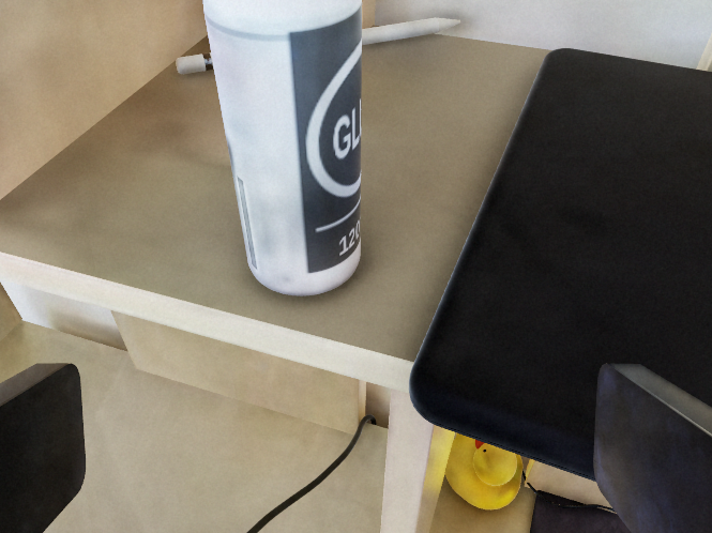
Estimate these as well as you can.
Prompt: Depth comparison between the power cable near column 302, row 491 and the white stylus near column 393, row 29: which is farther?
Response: The power cable

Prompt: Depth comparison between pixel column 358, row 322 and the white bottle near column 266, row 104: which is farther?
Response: Pixel column 358, row 322

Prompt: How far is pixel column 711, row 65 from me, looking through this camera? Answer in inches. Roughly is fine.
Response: Roughly 12 inches

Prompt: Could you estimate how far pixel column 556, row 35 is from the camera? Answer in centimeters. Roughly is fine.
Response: Roughly 38 centimeters

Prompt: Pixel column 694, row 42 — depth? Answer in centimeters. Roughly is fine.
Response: Roughly 36 centimeters

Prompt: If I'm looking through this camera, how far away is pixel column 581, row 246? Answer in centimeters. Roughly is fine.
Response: Roughly 21 centimeters

